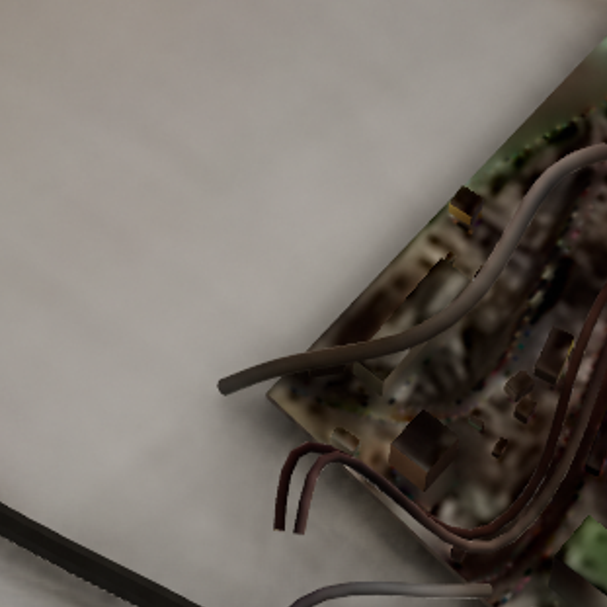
camera-to-surface at 426,410 distance:
584 mm.
the surface at 561,170 distance to camera:
596 mm.
camera-to-surface at 445,391 distance:
586 mm.
depth at the surface at 151,584:
568 mm.
the surface at 592,90 z-depth:
619 mm.
